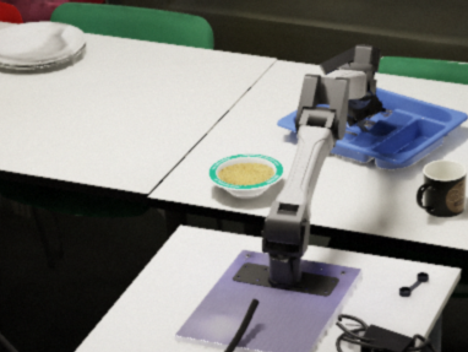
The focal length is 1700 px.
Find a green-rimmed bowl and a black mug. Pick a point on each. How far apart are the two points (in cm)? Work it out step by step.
Green-rimmed bowl: pixel (233, 160), depth ≈ 369.4 cm
Black mug: pixel (446, 177), depth ≈ 358.0 cm
Difference across the image ≈ 45.6 cm
Depth difference = 369.4 − 358.0 = 11.4 cm
Total distance = √(difference across the image² + depth difference²) = √(45.6² + 11.4²) = 47.0 cm
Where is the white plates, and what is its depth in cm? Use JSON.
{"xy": [11, 48], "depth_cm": 433.4}
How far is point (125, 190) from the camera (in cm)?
368.4
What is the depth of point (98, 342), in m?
3.120
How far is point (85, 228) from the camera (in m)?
5.025
